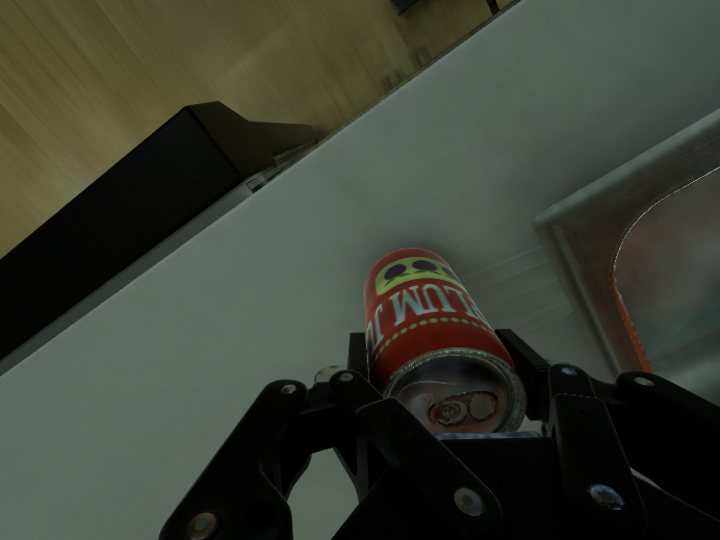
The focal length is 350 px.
How far does the surface at (506,484) lie from the point of view of this shot?
Options: 42 mm | 23 mm | 76 mm | 139 mm
Answer: 76 mm
Which has the lower depth value, the surface at (146,53) or the surface at (580,492)?
Options: the surface at (146,53) | the surface at (580,492)
Answer: the surface at (580,492)
Find the real distance, not the image one, between the surface at (146,53) and the surface at (512,37).
Options: 1076 mm | 612 mm
Answer: 1076 mm
Could you tell me how far apart the surface at (166,502) and the surface at (580,492) really are?
Options: 793 mm | 180 mm | 86 mm | 378 mm
Answer: 378 mm
the camera and the surface at (439,208) less than 500 mm apart?
Options: No | Yes
Answer: Yes
Of the two, the surface at (250,438) and the surface at (512,37), which one is farther back?
Options: the surface at (250,438) | the surface at (512,37)
Answer: the surface at (512,37)
If I'm looking through this camera, how far away is the surface at (166,502)?
Options: 319 mm | 544 mm
Answer: 319 mm
